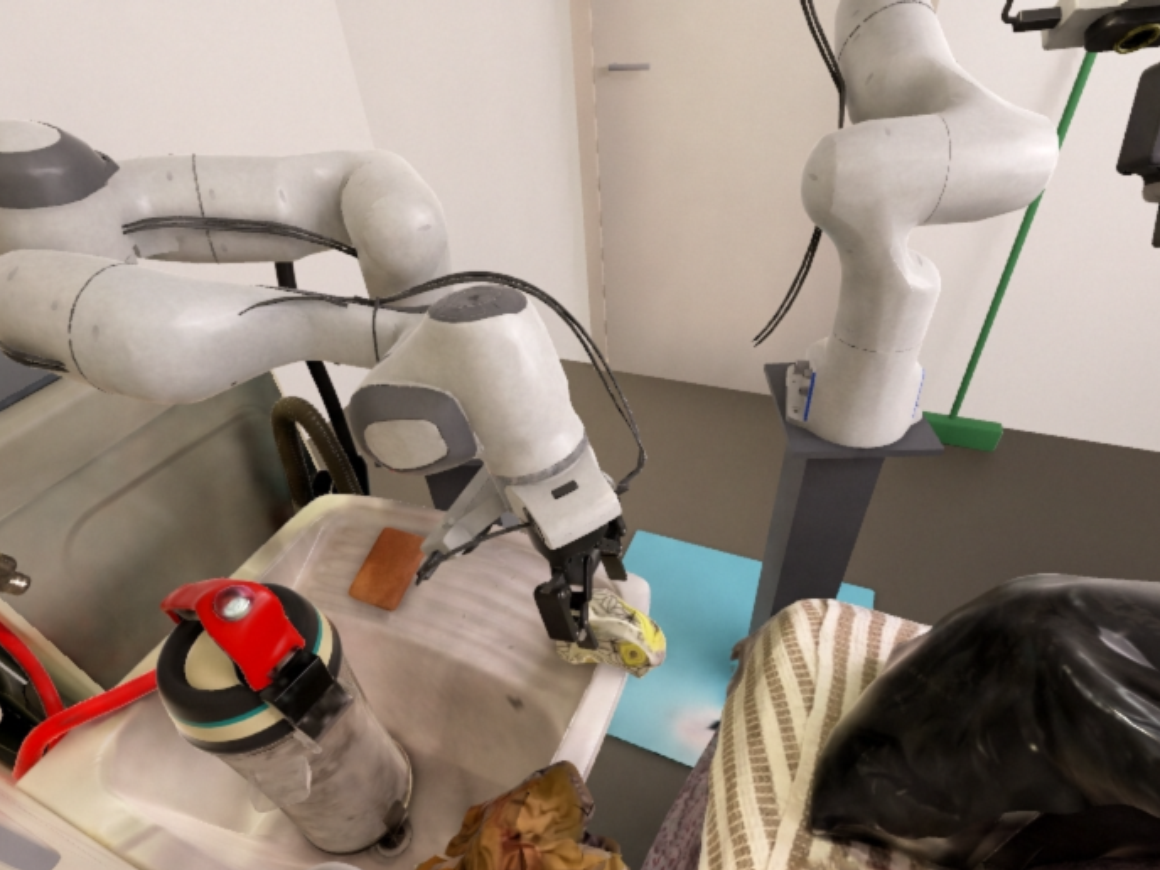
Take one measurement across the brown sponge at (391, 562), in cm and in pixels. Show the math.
Physical size ~ 10.2 cm
Edges: (370, 605), (406, 532)
Size in the image = sqrt((406 - 370)**2 + (605 - 532)**2) = 81 px
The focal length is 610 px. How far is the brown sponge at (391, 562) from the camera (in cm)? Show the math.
Distance = focal length * physical size / size in the image = 610 * 10.2 / 81 = 76.8 cm
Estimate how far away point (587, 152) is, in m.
1.925
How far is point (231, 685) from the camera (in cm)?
52.3
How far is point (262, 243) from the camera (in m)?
0.662
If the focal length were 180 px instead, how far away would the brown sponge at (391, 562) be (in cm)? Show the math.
Distance = focal length * physical size / size in the image = 180 * 10.2 / 81 = 22.7 cm
